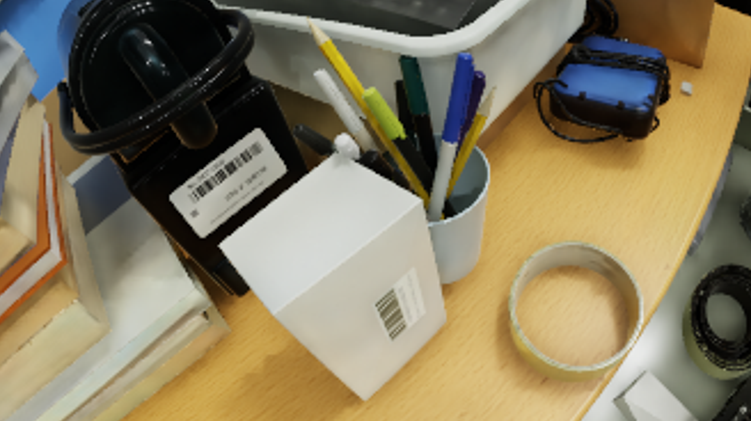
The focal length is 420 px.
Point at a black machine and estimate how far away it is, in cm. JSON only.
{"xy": [117, 65], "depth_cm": 19.0}
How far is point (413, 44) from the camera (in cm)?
19.9
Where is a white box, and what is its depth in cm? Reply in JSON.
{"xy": [351, 225], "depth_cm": 16.6}
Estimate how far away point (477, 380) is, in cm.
22.1
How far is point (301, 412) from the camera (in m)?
0.237
